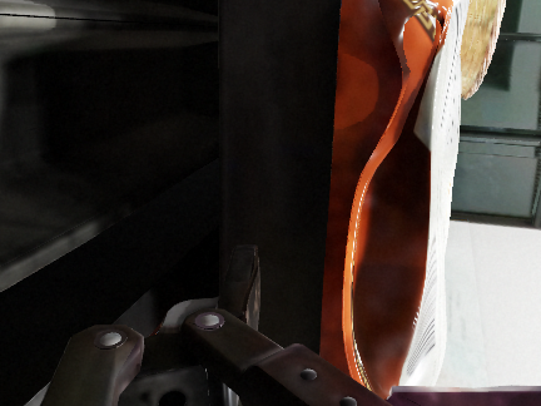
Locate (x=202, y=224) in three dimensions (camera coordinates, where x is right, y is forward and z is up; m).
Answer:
(-0.034, 0.279, -0.011)

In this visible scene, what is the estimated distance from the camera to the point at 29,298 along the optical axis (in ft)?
0.66

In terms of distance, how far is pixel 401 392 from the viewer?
96mm

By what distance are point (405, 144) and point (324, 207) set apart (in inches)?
1.87

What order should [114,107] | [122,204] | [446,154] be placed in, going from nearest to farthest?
1. [122,204]
2. [446,154]
3. [114,107]

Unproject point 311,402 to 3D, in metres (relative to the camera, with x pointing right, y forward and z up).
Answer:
(0.006, 0.084, -0.030)

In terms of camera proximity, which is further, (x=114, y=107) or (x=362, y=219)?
(x=114, y=107)

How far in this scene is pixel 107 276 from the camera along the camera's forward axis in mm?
219

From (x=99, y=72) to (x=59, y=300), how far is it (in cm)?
10.5

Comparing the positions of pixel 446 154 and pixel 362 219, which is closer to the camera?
pixel 362 219

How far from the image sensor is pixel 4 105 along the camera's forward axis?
19.6 centimetres

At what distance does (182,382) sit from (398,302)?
2.44 inches

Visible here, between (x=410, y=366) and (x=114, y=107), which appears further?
(x=114, y=107)

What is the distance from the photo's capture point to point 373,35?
0.13 m

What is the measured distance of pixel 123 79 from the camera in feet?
0.89

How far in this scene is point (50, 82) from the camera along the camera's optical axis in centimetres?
21.9

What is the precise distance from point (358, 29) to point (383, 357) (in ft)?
0.29

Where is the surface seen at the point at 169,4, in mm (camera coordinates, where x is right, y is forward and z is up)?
(-55, 305, 109)

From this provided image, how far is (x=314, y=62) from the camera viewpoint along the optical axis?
166 mm

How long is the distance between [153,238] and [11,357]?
99mm

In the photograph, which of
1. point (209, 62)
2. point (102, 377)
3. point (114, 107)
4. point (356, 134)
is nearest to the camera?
point (102, 377)

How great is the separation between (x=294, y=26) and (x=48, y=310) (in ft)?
0.41

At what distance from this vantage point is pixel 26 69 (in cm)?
20.5
